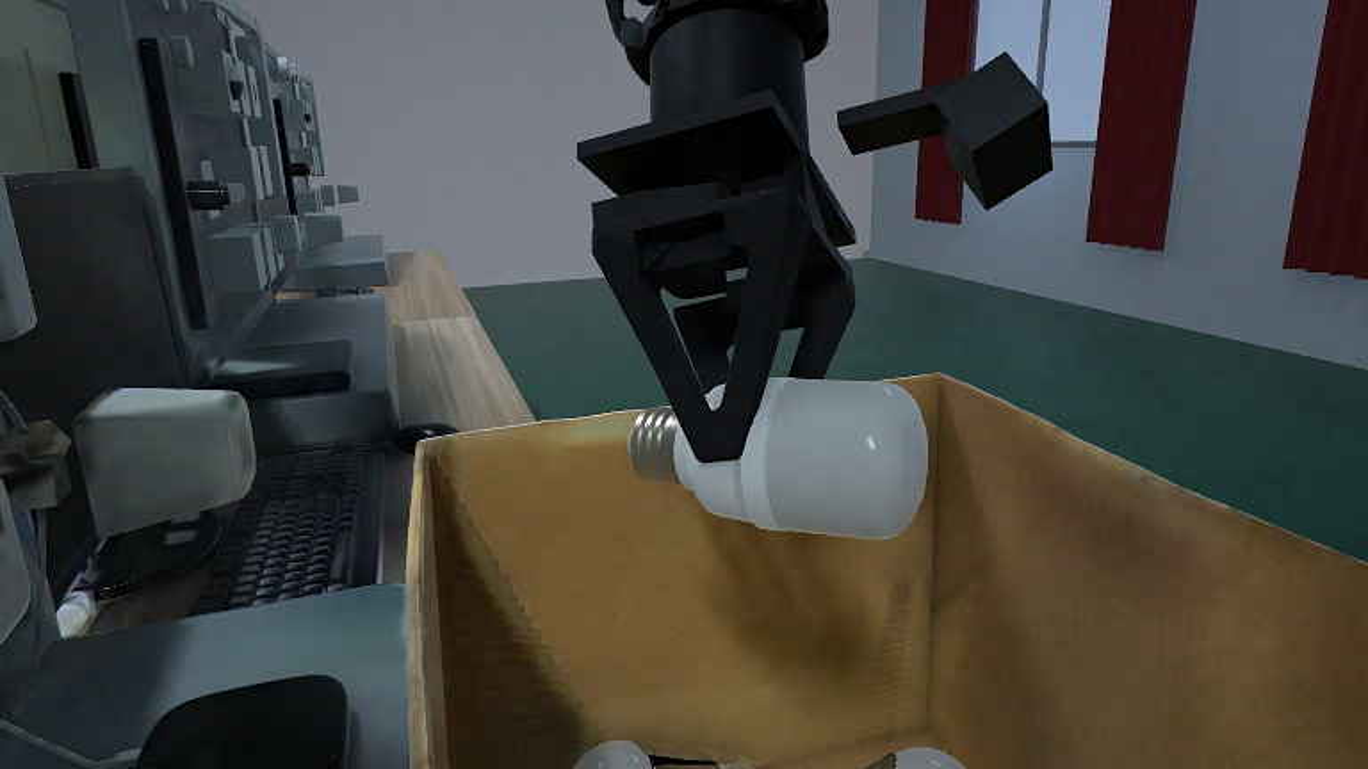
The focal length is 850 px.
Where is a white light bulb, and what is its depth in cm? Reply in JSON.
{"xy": [841, 474], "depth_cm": 23.8}
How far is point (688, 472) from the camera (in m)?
0.267
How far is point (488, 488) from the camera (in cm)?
44.0
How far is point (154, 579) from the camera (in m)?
0.785
